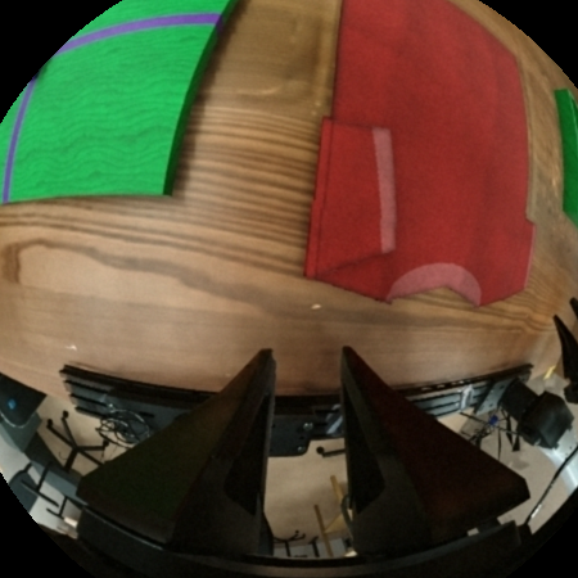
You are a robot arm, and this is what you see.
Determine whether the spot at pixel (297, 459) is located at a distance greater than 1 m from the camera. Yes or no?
yes
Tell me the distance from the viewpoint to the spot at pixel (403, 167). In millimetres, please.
159 mm
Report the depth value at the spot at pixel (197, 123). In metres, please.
0.133 m
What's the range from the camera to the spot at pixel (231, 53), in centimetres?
11.6 cm
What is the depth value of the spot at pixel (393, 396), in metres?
0.052 m
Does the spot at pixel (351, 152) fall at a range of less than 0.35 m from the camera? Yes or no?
yes
